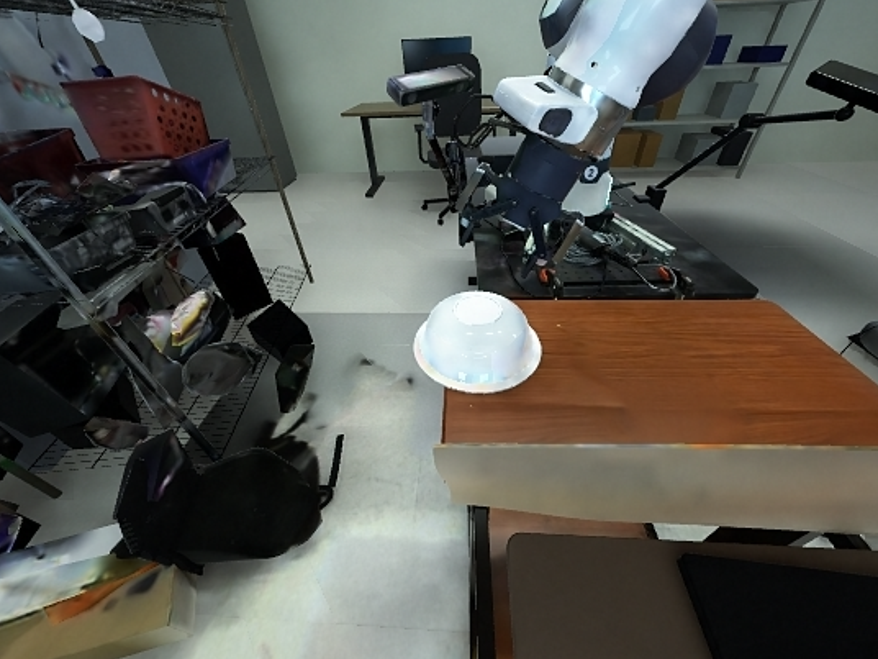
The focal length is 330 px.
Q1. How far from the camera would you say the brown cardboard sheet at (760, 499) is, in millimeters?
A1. 325

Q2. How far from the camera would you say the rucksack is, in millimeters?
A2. 878

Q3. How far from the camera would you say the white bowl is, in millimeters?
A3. 462

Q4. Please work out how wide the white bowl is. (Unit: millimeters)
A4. 166

